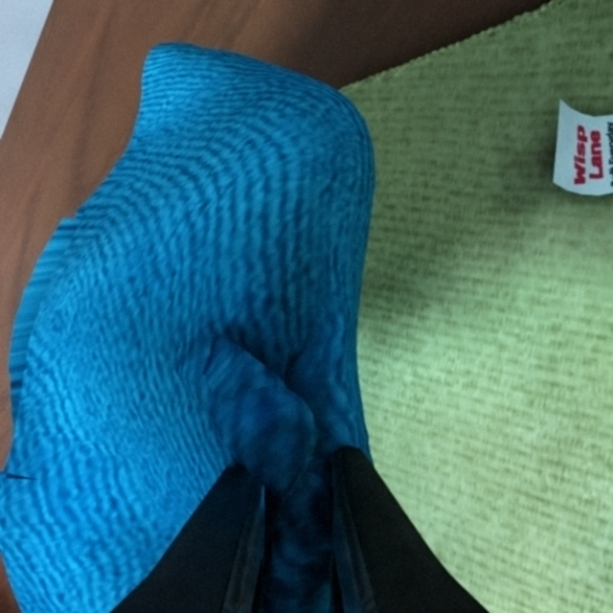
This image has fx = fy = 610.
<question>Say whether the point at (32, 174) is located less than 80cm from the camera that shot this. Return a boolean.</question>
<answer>True</answer>
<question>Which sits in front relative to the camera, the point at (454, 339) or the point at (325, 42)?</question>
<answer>The point at (454, 339) is the nearer one.</answer>
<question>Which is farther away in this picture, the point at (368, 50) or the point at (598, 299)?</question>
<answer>The point at (368, 50).</answer>
